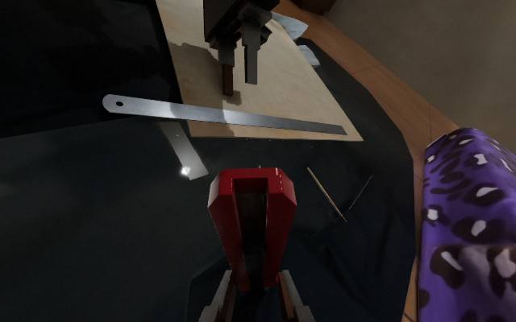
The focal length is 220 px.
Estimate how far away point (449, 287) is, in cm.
27.0
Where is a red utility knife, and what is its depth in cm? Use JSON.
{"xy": [261, 235], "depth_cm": 9.8}
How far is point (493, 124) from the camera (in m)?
1.326
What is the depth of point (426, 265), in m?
0.317
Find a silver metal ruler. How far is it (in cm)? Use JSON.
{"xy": [252, 118], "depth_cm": 34.5}
